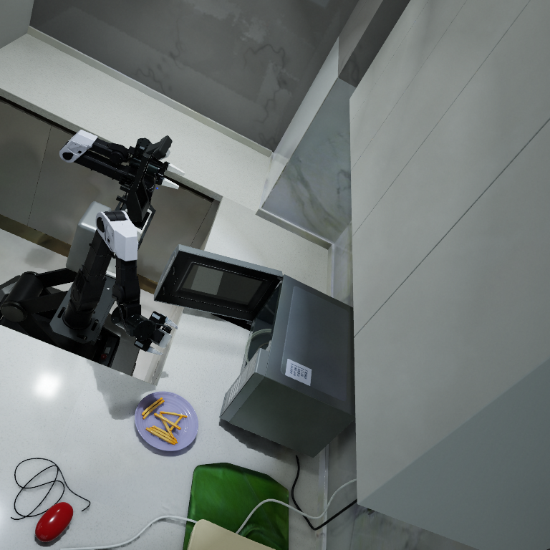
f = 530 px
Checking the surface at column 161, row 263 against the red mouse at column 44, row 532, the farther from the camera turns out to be the surface at column 161, row 263.
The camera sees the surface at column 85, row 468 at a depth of 1.41 meters.
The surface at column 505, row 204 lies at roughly 0.82 meters from the camera.
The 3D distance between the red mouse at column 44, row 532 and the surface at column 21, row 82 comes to 2.04 meters.
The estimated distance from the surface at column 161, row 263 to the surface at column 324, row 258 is 0.92 meters.
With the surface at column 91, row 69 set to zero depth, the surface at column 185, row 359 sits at -1.05 meters.
